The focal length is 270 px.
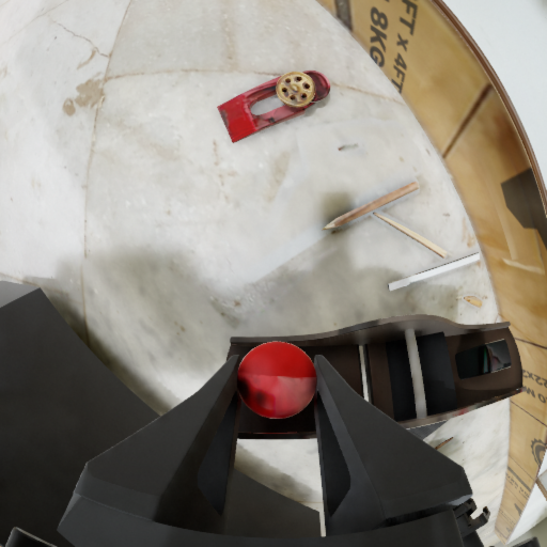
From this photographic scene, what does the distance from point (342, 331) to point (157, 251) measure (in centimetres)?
19.0

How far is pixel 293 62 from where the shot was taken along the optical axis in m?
0.186

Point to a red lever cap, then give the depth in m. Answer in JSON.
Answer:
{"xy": [239, 112], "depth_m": 0.196}

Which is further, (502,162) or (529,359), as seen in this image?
(529,359)

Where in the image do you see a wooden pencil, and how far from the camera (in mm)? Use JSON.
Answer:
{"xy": [356, 212], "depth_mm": 214}

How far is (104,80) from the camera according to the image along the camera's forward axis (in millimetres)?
189

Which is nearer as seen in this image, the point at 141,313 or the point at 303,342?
the point at 303,342

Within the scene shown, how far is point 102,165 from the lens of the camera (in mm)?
216

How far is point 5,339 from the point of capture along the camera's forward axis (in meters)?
0.147

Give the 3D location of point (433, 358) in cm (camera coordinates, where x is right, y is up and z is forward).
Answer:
(8.2, -4.4, 11.9)

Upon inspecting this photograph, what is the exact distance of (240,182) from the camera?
218mm

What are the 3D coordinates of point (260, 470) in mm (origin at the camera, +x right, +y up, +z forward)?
(-19, -287, 323)

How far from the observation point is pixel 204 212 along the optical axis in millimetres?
227

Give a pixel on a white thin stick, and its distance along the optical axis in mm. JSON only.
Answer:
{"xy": [420, 275], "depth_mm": 230}

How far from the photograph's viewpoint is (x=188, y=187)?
22.1cm

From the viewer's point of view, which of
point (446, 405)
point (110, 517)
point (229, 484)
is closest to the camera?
point (110, 517)

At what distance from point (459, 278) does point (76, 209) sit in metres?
0.405

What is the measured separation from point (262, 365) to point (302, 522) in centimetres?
35.5

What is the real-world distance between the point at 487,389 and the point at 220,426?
0.480 ft

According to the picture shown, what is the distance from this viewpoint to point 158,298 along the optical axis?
0.251 meters

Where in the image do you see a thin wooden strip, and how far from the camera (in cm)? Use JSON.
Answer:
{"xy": [401, 229], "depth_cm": 22.0}
